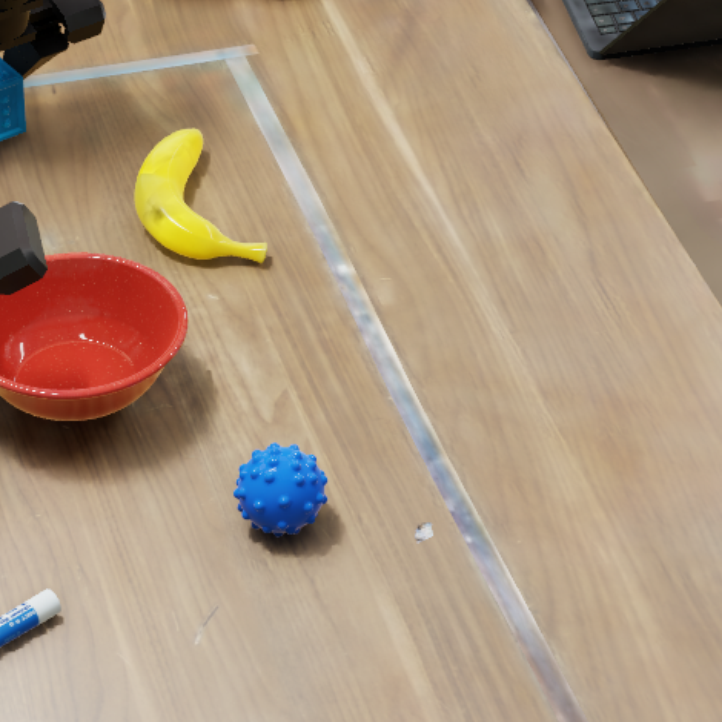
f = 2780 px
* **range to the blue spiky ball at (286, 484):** 1.88 metres
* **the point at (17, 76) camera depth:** 2.24 metres
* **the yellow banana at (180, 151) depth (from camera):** 2.21 metres
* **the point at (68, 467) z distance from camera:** 1.97 metres
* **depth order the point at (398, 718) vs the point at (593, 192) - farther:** The point at (593, 192)
